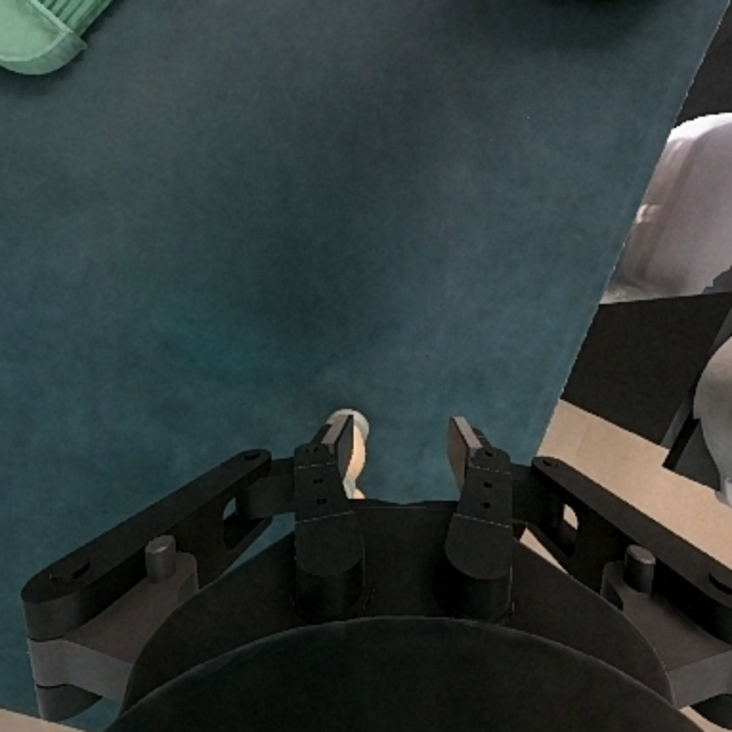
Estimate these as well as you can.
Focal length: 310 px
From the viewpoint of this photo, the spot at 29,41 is 9 inches away.
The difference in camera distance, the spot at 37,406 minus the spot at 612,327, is -2 inches.
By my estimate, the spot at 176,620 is 2 inches from the camera.
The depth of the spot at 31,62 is 9 inches.
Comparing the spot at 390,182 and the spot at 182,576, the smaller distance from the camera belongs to the spot at 182,576.
